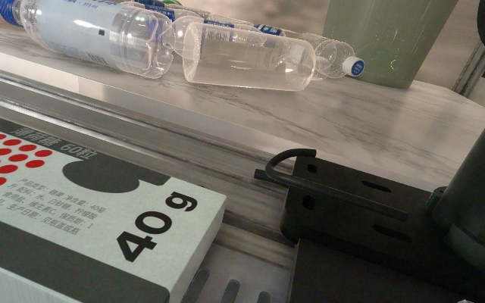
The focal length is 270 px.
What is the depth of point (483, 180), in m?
0.107
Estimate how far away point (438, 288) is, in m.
0.099
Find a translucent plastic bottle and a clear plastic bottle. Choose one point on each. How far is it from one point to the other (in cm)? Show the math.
Translucent plastic bottle: pixel (272, 67), depth ≈ 29.1 cm
Clear plastic bottle: pixel (71, 30), depth ≈ 24.7 cm
Gap across the image ≈ 18.8 cm
Depth gap = 29.1 - 24.7 = 4.4 cm
Distance = √(gap across the image² + depth gap²) = √(18.8² + 4.4²) = 19.3 cm
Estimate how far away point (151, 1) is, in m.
0.450
